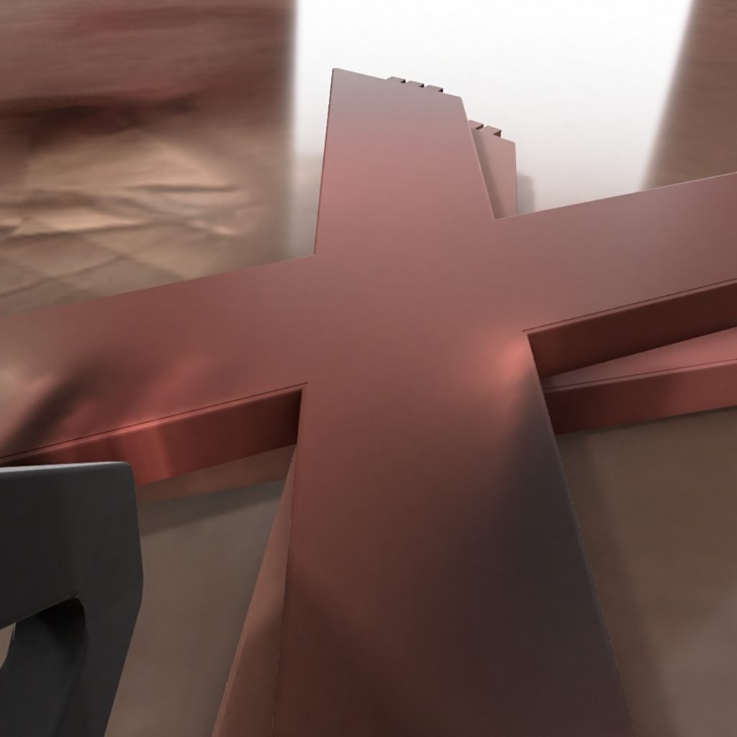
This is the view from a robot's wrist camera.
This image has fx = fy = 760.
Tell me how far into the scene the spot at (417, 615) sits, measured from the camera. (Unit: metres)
Estimated at 0.082 metres.

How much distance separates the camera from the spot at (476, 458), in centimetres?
Depth: 10.0 centimetres.

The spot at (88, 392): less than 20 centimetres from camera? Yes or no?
yes

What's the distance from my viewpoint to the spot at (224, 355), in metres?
0.116 metres or so.

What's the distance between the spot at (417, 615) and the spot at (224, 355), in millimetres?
52 millimetres or so.

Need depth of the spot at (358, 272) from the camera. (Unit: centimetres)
It's 13.4 centimetres away.

